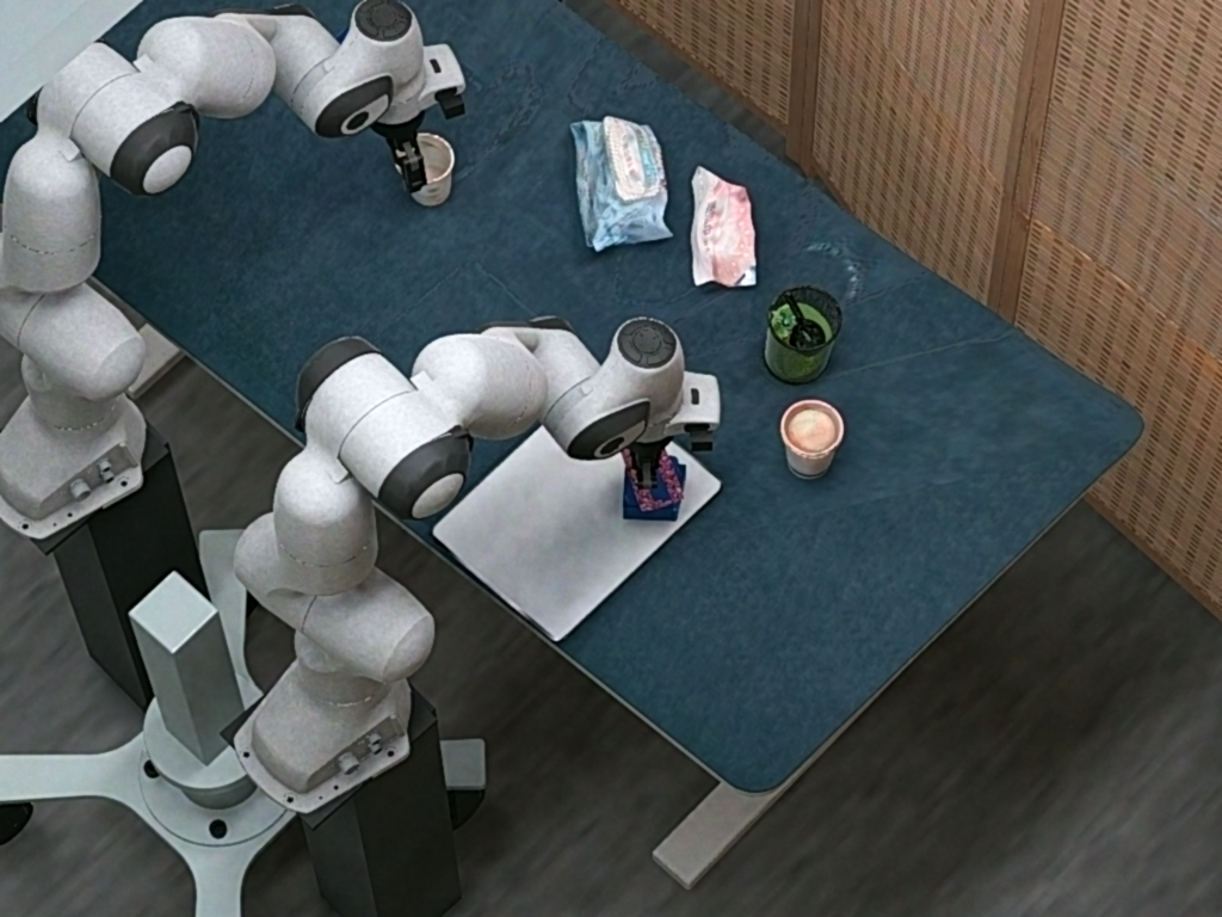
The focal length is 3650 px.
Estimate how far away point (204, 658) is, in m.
4.543
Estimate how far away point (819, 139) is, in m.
5.464
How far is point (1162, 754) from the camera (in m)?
5.184
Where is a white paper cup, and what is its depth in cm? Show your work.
Position in the image: (815, 465)
Edge pixels: (782, 439), (841, 439)
Size in the image = 841 − 782 = 59 px
Physical size ≈ 7.2 cm
Depth = focal length × physical size / size in the image = 3650 × 7.2 / 59 = 445.4 cm
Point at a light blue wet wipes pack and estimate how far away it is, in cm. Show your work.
Position in the image: (611, 158)
Edge pixels: (611, 117), (629, 243)
Size in the image = √((629 − 611)² + (243 − 117)²) = 127 px
Physical size ≈ 16.8 cm
Depth = focal length × physical size / size in the image = 3650 × 16.8 / 127 = 482.8 cm
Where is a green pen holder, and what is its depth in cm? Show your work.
Position in the image: (797, 370)
Edge pixels: (783, 383), (815, 286)
Size in the image = √((815 − 783)² + (383 − 286)²) = 102 px
Physical size ≈ 13.4 cm
Depth = focal length × physical size / size in the image = 3650 × 13.4 / 102 = 479.5 cm
